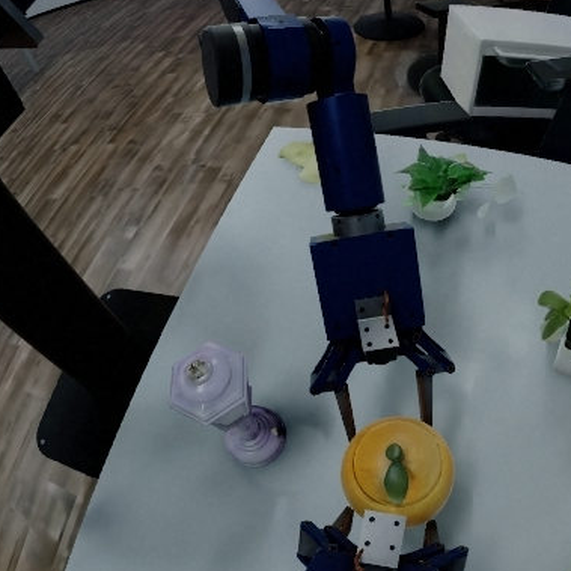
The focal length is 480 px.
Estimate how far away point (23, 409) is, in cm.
149.6
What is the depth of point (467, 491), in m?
0.487
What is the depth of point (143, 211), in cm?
189.1
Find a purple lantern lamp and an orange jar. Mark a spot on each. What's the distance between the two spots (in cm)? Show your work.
Purple lantern lamp: pixel (211, 392), depth ~ 38.6 cm
Orange jar: pixel (428, 506), depth ~ 36.3 cm
Gap in the image plane ~ 20.0 cm
Depth gap = 38.6 - 36.3 = 2.3 cm
Distance = sqrt(gap in the image plane**2 + depth gap**2) = sqrt(20.0**2 + 2.3**2) = 20.1 cm
